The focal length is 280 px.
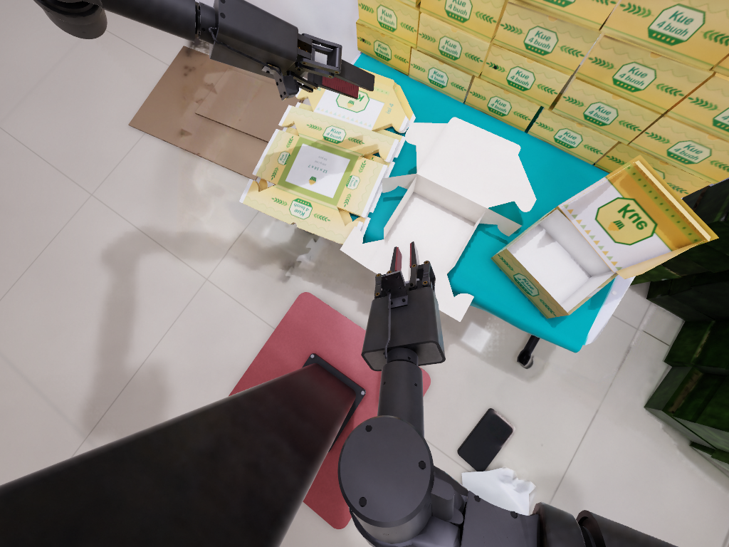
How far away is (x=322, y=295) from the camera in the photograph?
905 millimetres

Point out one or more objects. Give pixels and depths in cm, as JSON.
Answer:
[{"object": "phone", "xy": [474, 454], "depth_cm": 76.9}, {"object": "open yellow snack box", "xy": [552, 270], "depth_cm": 52.7}]

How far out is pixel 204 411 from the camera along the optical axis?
0.31 metres

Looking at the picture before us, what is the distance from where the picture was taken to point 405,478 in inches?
6.51

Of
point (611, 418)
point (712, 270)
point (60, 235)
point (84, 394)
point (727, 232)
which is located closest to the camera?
point (727, 232)

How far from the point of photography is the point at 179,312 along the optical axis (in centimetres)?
93.2

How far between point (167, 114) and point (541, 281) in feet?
4.58

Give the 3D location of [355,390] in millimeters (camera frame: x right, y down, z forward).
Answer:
(-25, 330, 792)

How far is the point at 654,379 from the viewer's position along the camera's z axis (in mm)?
780

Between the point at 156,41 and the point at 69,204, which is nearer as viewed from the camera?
the point at 69,204

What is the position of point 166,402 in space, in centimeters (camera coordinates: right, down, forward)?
(-61.7, 40.2, 87.4)

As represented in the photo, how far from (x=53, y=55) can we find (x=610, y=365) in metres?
2.42

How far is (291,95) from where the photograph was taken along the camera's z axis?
41.1cm

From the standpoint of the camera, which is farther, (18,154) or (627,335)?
(18,154)

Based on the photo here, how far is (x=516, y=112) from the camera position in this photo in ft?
1.86

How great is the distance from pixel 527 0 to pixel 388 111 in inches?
11.05

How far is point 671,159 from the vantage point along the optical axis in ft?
1.56

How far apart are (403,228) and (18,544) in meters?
0.54
